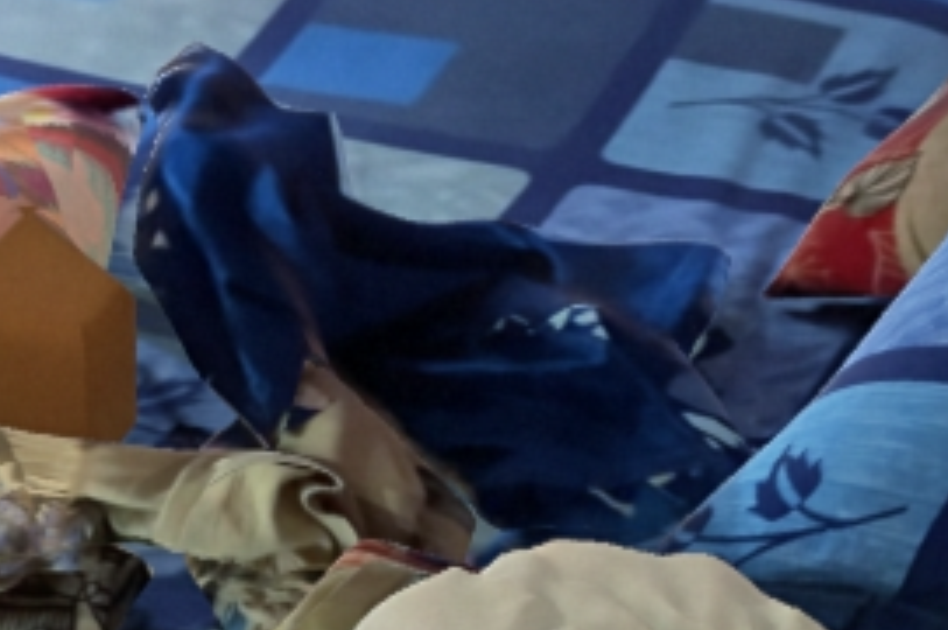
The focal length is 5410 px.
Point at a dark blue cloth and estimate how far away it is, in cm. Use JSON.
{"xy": [554, 348], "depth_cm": 259.5}
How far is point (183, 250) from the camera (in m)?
2.569
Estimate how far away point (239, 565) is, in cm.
245.9
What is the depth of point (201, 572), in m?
2.467
